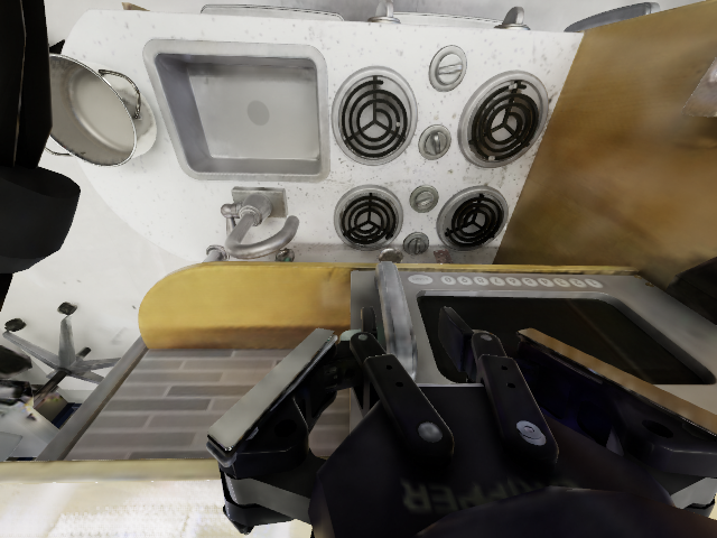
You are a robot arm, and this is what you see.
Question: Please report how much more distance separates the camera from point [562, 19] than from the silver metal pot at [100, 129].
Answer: The distance from the camera to point [562, 19] exceeds that to the silver metal pot at [100, 129] by 14.2 inches.

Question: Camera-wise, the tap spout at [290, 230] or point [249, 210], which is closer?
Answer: Measured from the camera, the closer of the tap spout at [290, 230] and point [249, 210] is the tap spout at [290, 230].

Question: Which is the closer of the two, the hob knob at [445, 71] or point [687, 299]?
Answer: Of the hob knob at [445, 71] and point [687, 299], the one in front from the camera's view is point [687, 299].

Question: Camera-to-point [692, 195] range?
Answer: Seen from the camera, point [692, 195] lies at a depth of 9.4 inches.

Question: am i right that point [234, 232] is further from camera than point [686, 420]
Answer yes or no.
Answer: yes

